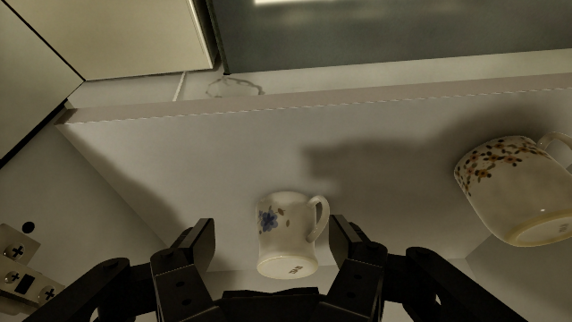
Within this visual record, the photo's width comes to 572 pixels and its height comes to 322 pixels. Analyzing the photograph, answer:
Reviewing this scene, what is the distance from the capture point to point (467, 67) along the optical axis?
2.441 ft

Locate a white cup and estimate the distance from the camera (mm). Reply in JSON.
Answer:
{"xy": [527, 181], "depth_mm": 170}

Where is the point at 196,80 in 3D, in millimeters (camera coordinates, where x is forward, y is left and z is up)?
(796, 289, 257)

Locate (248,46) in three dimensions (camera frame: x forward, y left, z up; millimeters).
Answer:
(751, 112, 348)

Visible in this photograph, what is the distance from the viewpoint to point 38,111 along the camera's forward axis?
0.164 metres

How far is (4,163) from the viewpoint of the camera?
147mm

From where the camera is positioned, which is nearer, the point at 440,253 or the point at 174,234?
the point at 174,234

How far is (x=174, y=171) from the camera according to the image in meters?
0.218

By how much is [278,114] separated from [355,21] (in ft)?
2.221

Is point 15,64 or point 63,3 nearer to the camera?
point 15,64

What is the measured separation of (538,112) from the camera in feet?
0.600

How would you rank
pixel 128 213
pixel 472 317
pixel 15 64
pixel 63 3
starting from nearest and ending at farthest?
pixel 472 317, pixel 15 64, pixel 128 213, pixel 63 3

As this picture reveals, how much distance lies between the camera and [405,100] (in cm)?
17.2

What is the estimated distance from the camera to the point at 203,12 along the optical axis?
754 millimetres

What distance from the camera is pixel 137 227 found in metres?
0.265

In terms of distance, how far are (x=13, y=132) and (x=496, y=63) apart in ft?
3.398

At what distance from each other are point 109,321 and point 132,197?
0.178 meters

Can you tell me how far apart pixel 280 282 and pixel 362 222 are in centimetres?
16.9
